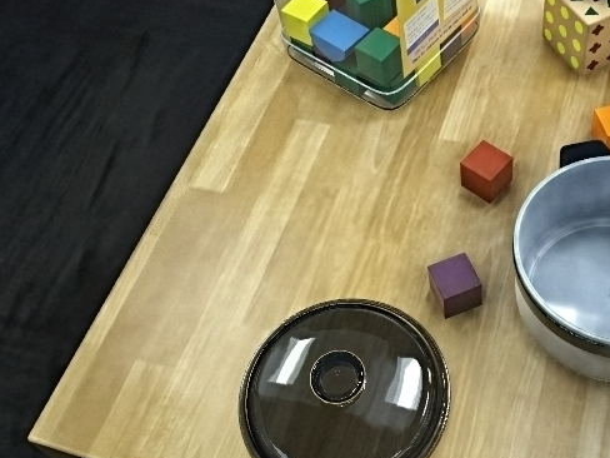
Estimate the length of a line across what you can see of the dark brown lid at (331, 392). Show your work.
Real span ≈ 12.3 cm
Edges: (240, 392), (451, 392)
Span in pixels = 451 - 240 = 211 px
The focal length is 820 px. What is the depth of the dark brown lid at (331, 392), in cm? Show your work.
Depth = focal length · real span / span in pixels = 820 · 12.3 / 211 = 47.8 cm
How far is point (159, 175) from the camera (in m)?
1.553
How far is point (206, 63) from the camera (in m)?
1.722
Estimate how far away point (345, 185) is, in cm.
57.5
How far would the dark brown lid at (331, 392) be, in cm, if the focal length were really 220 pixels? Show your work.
Depth = focal length · real span / span in pixels = 220 · 12.3 / 211 = 12.8 cm
